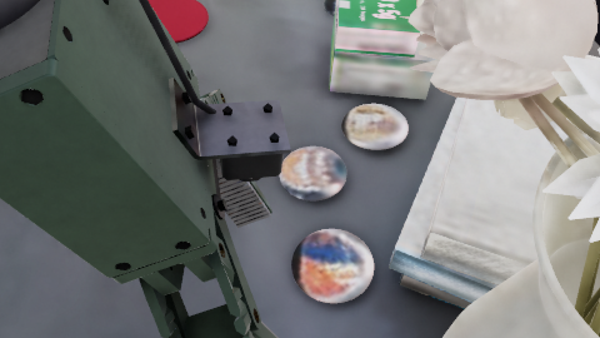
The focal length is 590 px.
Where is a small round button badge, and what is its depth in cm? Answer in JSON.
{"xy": [314, 261], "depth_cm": 43.3}
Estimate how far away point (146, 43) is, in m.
0.210
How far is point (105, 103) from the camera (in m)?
0.158
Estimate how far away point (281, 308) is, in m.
0.414
